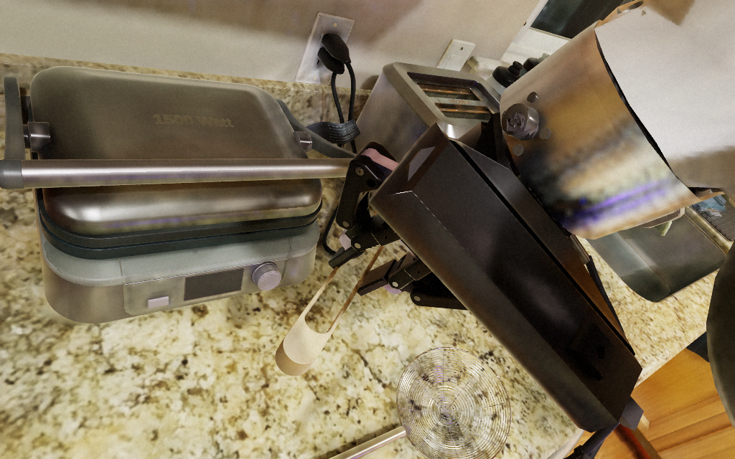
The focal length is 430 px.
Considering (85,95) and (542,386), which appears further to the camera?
(85,95)

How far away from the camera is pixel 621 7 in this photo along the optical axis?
0.565 ft

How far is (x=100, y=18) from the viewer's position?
1.717ft

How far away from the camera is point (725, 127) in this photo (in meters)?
0.145

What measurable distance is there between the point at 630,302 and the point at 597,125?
901mm

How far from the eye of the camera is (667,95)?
0.147 meters

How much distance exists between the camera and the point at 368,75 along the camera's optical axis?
79.9 centimetres

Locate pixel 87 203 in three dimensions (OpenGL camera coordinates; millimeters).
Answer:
(-245, 23, -381)

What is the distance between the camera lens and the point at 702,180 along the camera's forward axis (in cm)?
15.8

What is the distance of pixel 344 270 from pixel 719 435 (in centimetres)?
177.0

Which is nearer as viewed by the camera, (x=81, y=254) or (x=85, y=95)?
(x=81, y=254)

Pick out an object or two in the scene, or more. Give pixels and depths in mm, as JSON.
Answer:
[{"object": "metal utensil", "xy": [391, 437], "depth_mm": 478}, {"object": "black power plug", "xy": [334, 45], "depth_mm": 661}]

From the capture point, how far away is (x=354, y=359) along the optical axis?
0.547m

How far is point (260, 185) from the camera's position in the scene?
0.479 meters

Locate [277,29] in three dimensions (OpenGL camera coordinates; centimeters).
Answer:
(-13.3, 29.6, -64.2)

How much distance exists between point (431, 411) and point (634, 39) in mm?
487

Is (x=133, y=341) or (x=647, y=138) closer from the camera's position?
(x=647, y=138)

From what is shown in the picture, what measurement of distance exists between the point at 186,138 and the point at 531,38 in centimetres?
89.5
